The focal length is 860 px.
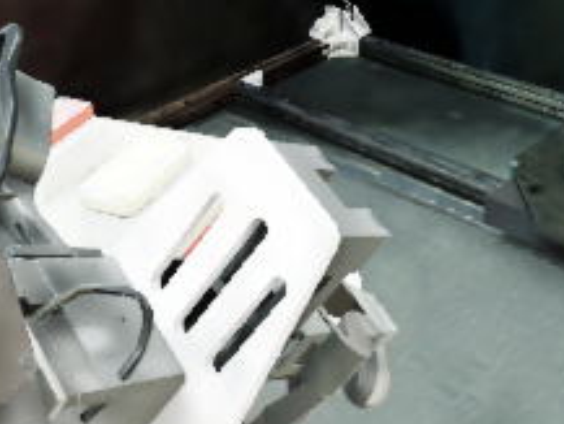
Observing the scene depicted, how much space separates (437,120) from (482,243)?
20.6 cm

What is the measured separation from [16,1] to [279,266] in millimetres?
555

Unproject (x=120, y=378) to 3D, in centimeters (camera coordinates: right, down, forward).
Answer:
(-4.1, 4.2, 21.7)

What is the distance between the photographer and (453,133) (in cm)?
80.7

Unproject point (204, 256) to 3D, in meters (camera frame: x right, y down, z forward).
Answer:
(-0.021, 0.012, 0.231)

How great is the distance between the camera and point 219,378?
0.746 ft

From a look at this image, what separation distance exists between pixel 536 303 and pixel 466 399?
0.358 feet

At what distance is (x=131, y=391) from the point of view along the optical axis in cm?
21.8

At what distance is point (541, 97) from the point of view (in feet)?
2.69

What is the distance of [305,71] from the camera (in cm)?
94.4

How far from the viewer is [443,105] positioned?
0.86 metres

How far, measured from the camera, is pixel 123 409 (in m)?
0.22

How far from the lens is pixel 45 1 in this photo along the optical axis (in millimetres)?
712

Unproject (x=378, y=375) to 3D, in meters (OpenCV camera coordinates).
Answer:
(0.034, 0.058, 0.306)

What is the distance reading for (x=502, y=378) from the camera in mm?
536
